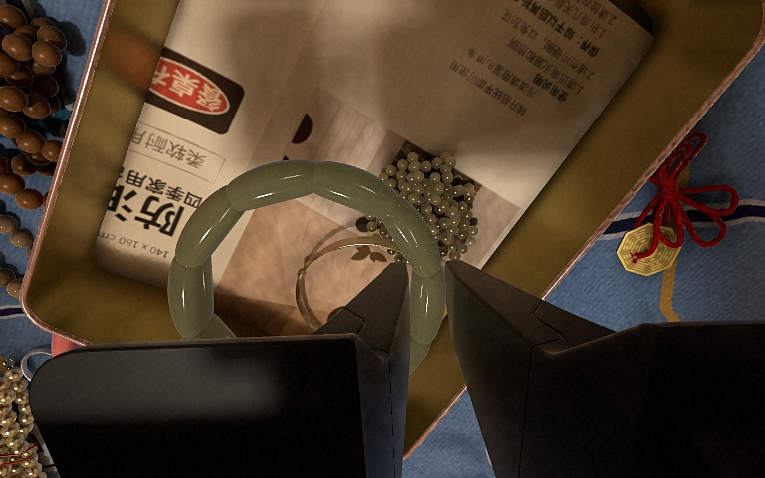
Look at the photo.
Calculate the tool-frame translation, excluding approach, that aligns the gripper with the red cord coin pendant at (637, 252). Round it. The gripper should go 10 cm right and 2 cm down.
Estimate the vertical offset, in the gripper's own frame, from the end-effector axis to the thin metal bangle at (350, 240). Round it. The gripper's vertical error to the thin metal bangle at (350, 240), expressed in its own frame, is 1 cm down.
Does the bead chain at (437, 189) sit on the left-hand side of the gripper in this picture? No
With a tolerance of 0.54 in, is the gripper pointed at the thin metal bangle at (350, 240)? No
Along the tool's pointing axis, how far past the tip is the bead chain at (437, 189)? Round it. 6 cm forward.
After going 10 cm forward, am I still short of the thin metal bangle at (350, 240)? No
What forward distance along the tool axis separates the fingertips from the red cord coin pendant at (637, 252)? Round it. Approximately 7 cm.
